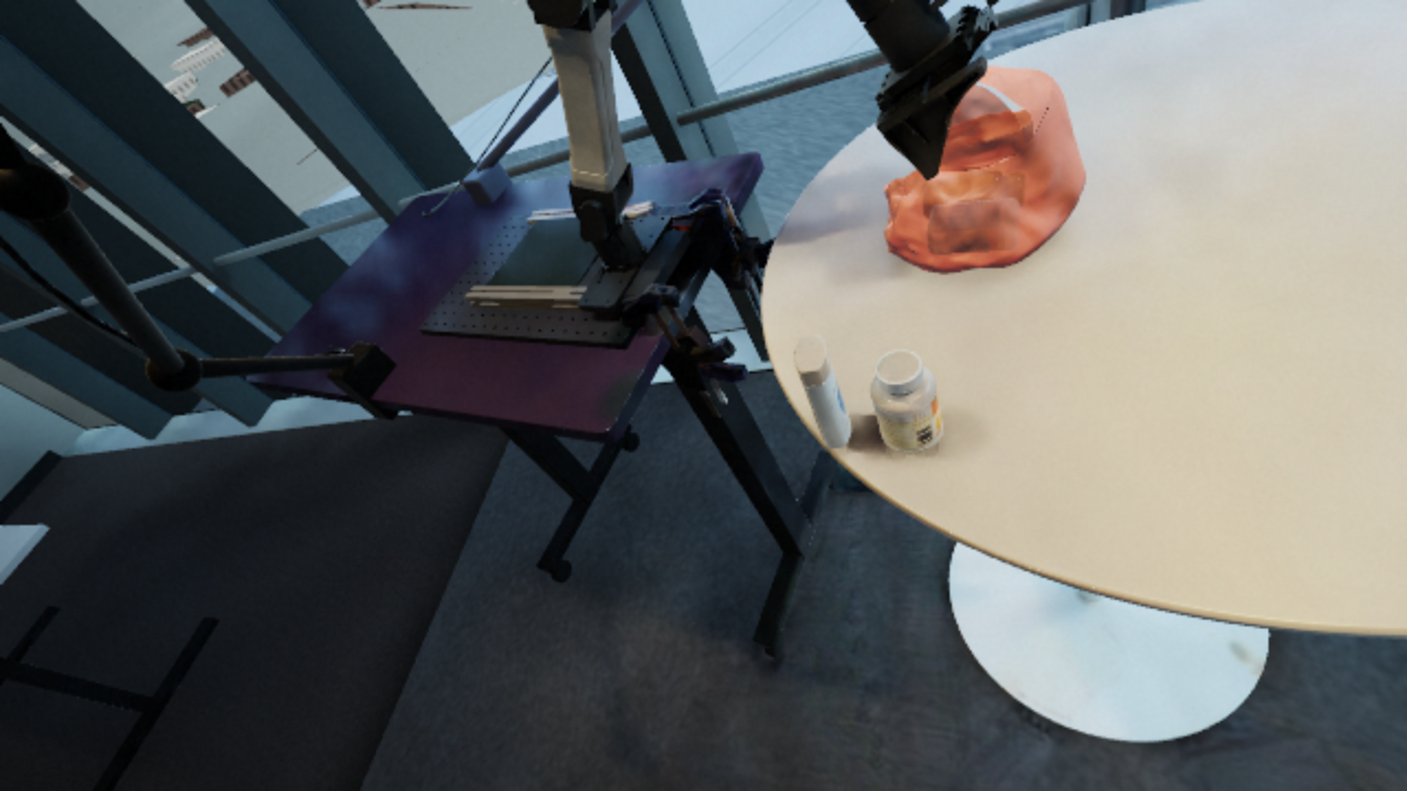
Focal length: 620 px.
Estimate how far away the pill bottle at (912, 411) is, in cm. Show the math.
Real size: about 5.3 cm
Opposite edges: (877, 420), (938, 406)
Size in pixels = sqrt((938 - 877)^2 + (420 - 406)^2) = 63 px
Depth = focal length * real size / size in pixels = 620 * 5.3 / 63 = 52.2 cm
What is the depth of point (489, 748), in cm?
171.7
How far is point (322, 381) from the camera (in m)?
1.12
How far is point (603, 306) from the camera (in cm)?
85.9
